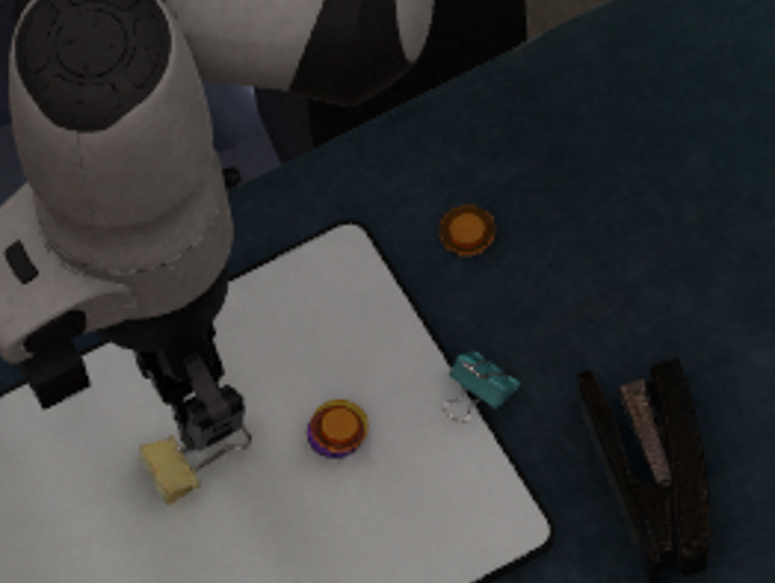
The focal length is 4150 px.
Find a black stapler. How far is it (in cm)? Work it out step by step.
Location: (667, 430)
Opposite edges: (630, 382), (685, 577)
Size in pixels = sqrt((685 - 630)^2 + (577 - 382)^2) = 203 px
True size ≈ 10.9 cm
Distance from the camera = focal length * true size / size in pixels = 4150 * 10.9 / 203 = 222.8 cm
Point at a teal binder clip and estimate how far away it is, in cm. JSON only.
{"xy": [495, 392], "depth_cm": 217.8}
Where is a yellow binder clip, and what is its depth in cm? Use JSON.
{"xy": [170, 477], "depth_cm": 215.7}
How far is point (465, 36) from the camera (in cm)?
244.9
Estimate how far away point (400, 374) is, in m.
2.197
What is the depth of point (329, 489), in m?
2.163
